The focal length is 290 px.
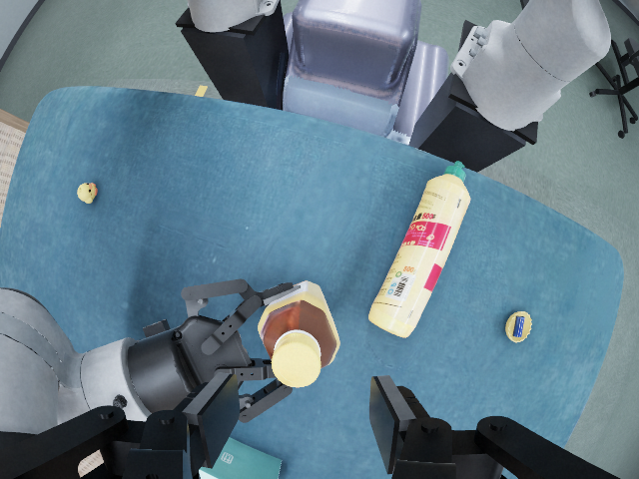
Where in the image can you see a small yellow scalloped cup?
(525, 327)

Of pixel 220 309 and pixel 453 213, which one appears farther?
pixel 220 309

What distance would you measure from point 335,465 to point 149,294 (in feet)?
1.247

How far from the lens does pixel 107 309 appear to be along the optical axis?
358 mm

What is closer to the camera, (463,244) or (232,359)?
(232,359)

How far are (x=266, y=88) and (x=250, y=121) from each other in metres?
0.265

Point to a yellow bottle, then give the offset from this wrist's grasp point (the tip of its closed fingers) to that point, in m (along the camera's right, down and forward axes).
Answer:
(433, 239), offset (0.135, -0.063, 0.203)

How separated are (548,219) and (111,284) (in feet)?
2.309

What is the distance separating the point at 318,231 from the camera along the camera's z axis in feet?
1.187

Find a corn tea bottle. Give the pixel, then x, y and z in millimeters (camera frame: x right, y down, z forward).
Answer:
(298, 315), at (-15, 52, 191)

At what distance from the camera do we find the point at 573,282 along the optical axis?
35.3 cm

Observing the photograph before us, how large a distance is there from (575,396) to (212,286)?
664mm

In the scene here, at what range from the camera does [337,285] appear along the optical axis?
358 millimetres

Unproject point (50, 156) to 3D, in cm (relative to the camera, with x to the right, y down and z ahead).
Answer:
(-53.9, -16.7, 37.5)

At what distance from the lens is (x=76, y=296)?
0.359 metres

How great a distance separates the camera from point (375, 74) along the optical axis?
0.466 m

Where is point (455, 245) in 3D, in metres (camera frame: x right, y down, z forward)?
(0.185, 0.009, 0.359)

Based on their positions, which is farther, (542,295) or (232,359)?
(542,295)

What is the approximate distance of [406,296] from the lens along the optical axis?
0.987 ft

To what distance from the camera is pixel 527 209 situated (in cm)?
36.1
